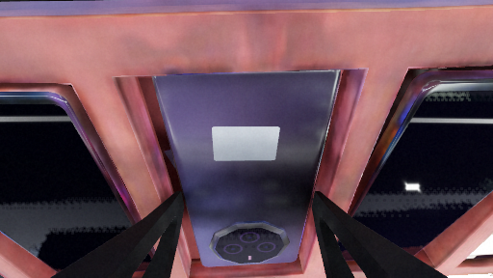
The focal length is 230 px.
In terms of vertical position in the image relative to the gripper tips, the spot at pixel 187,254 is further down.
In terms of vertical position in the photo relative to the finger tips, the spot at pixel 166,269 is further down.
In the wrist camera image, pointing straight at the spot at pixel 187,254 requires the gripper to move down.
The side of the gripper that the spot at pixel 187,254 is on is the left.
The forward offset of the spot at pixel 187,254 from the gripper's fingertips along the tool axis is 0.5 cm.
